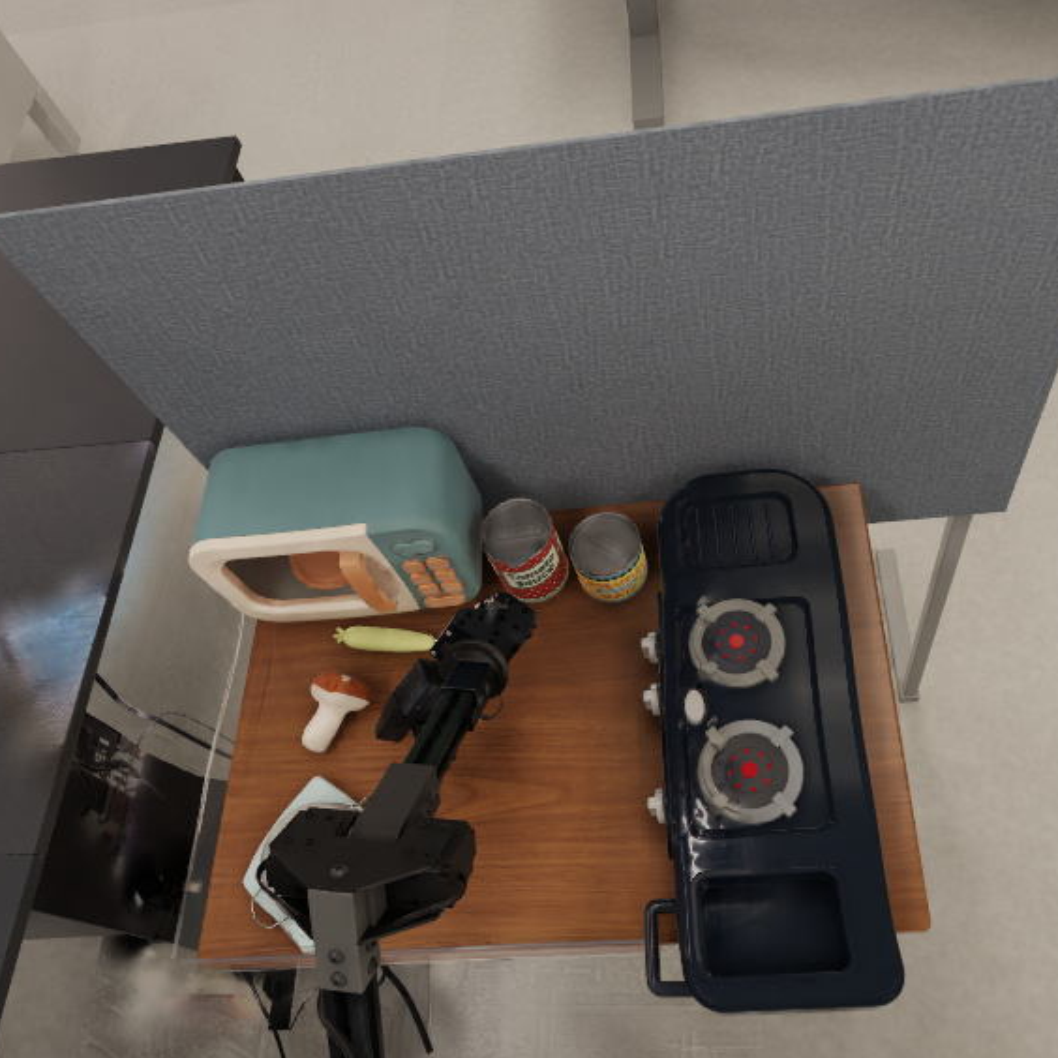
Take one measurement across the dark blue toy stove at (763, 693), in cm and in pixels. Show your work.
Real size ~ 45.5 cm
Edges: (754, 469), (777, 1014)
Size in the image = sqrt((777 - 754)**2 + (1014 - 469)**2) = 545 px
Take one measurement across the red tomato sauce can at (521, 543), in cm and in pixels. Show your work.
Real size ~ 10.2 cm
Edges: (501, 502), (549, 598)
Size in the image = sqrt((549 - 501)**2 + (598 - 502)**2) = 107 px
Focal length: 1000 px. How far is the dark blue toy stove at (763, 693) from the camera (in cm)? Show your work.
Distance from the camera = focal length * real size / size in the image = 1000 * 45.5 / 545 = 83.5 cm
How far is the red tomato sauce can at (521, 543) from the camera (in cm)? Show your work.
Distance from the camera = focal length * real size / size in the image = 1000 * 10.2 / 107 = 95.3 cm
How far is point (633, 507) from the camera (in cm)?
98.0
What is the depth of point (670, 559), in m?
0.895
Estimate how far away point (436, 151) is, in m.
2.321
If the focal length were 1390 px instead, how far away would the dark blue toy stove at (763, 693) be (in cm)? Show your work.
Distance from the camera = focal length * real size / size in the image = 1390 * 45.5 / 545 = 116.0 cm
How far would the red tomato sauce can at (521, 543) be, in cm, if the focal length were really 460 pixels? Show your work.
Distance from the camera = focal length * real size / size in the image = 460 * 10.2 / 107 = 43.9 cm
